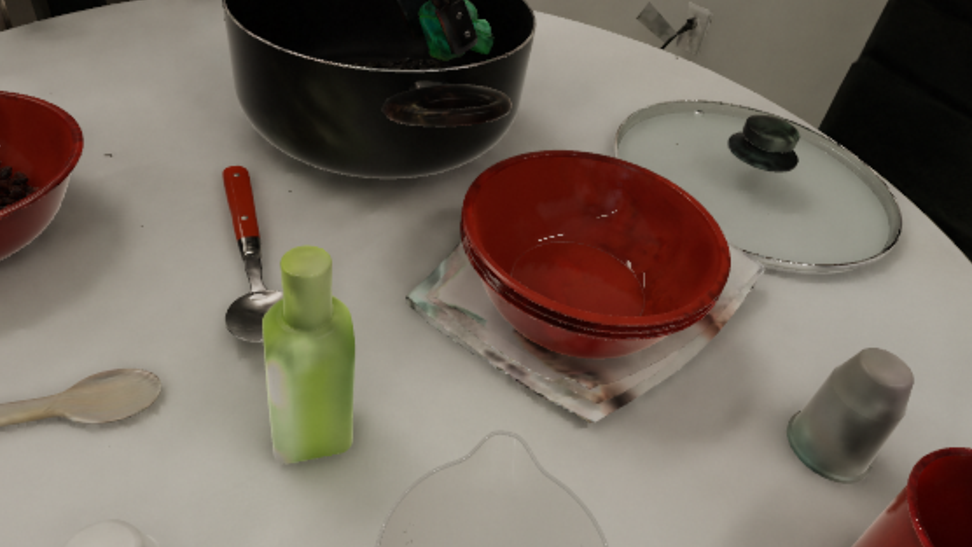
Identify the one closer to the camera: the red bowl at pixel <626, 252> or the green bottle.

the green bottle

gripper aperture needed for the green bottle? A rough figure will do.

4 cm

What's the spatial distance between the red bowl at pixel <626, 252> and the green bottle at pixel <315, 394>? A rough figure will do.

24 cm

